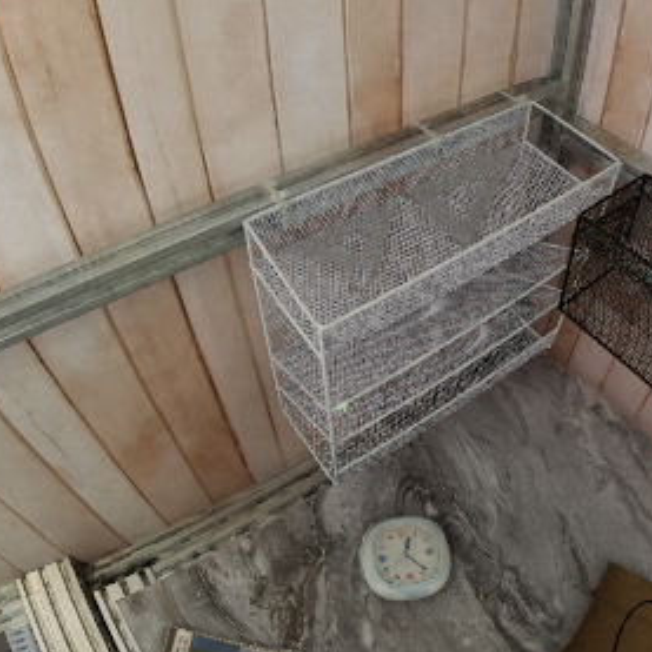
The camera sees pixel (314, 154) at a depth of 49cm.
For pixel (629, 415) versus pixel (137, 436), closer to the camera is pixel (137, 436).
A string stretched from pixel (629, 415) to the white wire basket rack at pixel (441, 304) would measure 41cm.
Seen from the camera, the white wire basket rack at pixel (441, 304) lies at a depth of 57cm.
Of pixel (309, 547) and pixel (326, 10), the one nearer the lens is pixel (326, 10).
